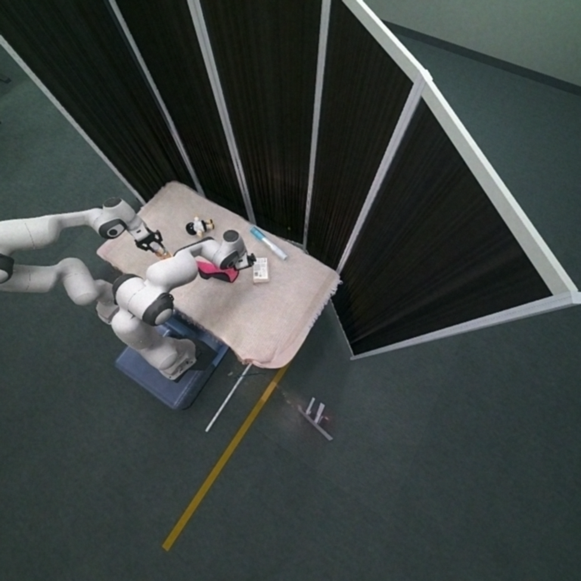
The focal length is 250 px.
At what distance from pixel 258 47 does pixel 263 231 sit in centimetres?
88.9

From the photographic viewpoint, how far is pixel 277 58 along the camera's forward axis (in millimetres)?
1010

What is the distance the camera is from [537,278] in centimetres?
48.0

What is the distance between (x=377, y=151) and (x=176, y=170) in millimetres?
1563

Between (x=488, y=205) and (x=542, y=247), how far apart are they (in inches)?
5.32

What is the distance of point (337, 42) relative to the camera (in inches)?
33.32

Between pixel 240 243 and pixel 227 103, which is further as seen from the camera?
pixel 227 103

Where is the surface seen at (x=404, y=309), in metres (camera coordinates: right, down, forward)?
(0.451, 0.076, 1.007)

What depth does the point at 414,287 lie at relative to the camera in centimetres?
88.8

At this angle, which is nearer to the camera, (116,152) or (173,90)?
(173,90)

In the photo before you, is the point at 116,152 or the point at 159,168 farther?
the point at 159,168

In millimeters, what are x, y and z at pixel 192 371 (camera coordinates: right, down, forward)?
(-666, 553, 1729)

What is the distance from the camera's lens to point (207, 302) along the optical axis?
1532 mm

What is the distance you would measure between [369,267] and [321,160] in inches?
23.89

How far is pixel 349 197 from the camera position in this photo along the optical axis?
3.898 ft

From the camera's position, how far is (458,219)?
622 millimetres

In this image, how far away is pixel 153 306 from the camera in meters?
0.818
